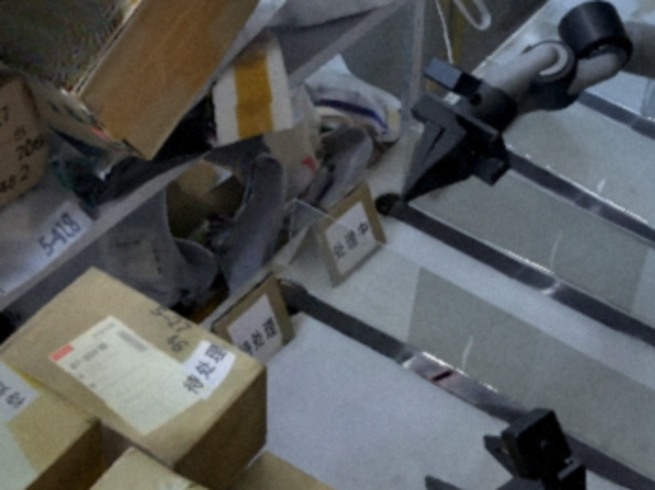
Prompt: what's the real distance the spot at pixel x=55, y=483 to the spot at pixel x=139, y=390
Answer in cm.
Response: About 14 centimeters.

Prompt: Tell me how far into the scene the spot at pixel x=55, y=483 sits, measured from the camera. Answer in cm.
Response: About 103 centimeters from the camera.

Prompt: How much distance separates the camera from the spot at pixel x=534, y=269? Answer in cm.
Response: Roughly 171 centimeters from the viewpoint.

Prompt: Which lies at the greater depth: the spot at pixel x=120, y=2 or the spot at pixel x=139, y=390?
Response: The spot at pixel x=120, y=2 sits farther back.

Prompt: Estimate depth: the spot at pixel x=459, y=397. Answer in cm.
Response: 157 centimeters from the camera.

